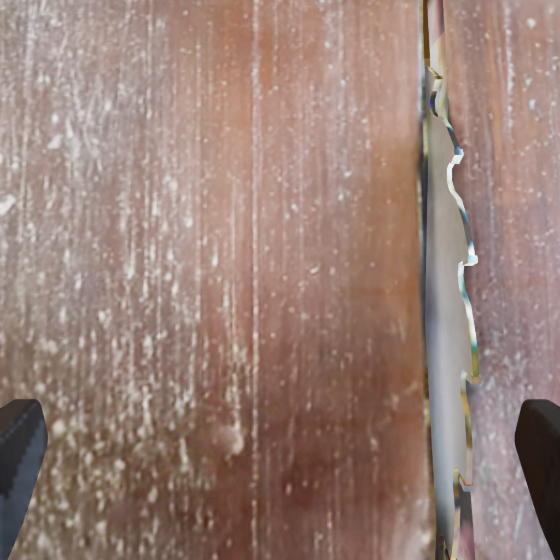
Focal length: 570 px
Input: Say the move that gets the fingers lined up with the surface at (485,540). Measure in cm. Leave out the unit. Positive means right and down.
Output: 7.6, 11.0
Input: Tell me how much farther the gripper must advance to line up with the surface at (485,540). Measure in cm. Leave out the unit.
Output: 6.3
Input: Which is more near to the fingers, the surface at (509,118) or the surface at (150,459)?
Output: surface at (150,459)
